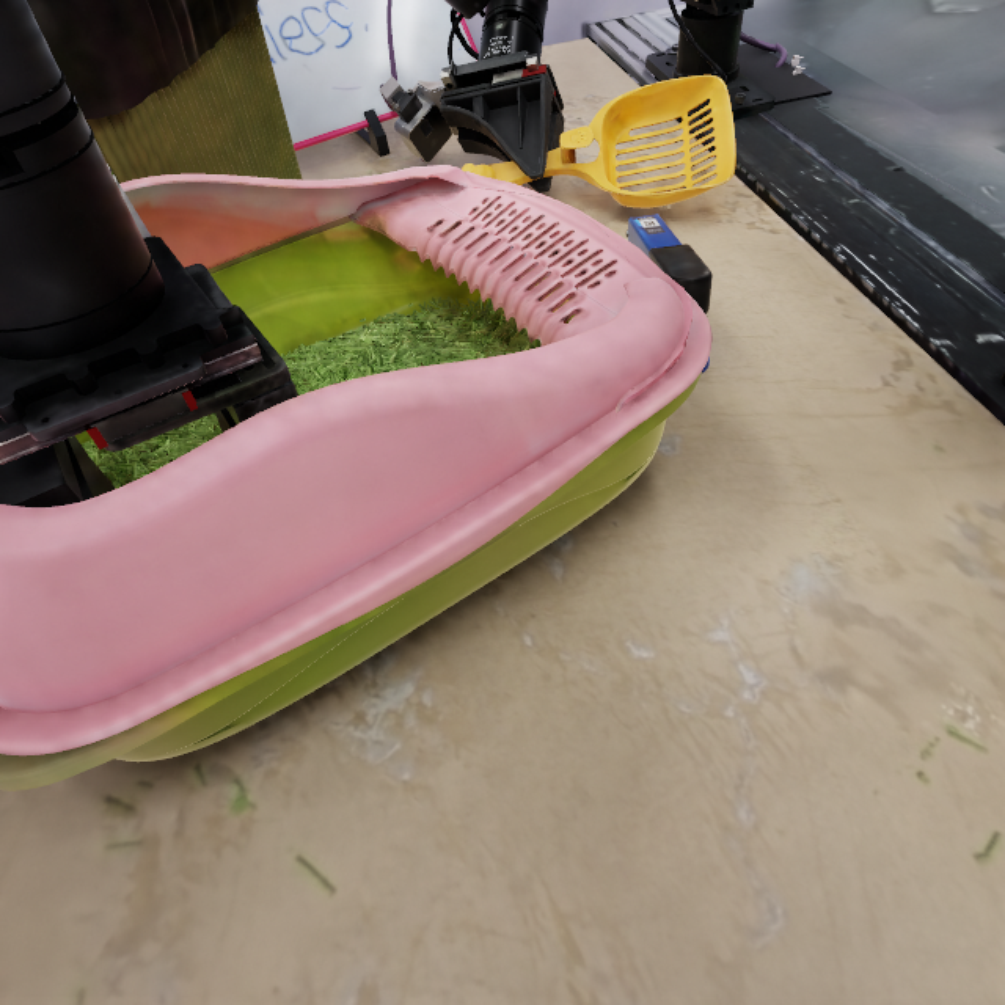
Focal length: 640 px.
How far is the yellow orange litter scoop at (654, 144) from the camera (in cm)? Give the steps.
Real size ~ 15.4 cm
Endpoints: (546, 166), (734, 129)
Size in the image = sqrt((734 - 546)**2 + (166 - 129)**2) = 192 px
Depth = focal length * real size / size in the image = 640 * 15.4 / 192 = 51.3 cm
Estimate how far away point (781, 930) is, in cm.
22.2
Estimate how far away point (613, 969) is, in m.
0.220
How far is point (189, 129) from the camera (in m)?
0.388
